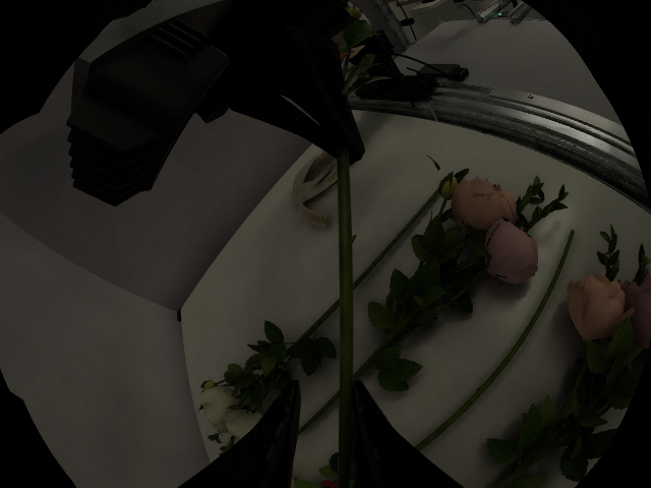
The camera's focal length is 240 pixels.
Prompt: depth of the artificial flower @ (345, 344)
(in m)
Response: 0.084

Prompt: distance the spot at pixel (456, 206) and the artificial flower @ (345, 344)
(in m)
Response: 0.180

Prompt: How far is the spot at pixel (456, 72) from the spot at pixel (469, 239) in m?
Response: 0.348

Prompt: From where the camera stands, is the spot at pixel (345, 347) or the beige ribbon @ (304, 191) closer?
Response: spot at pixel (345, 347)

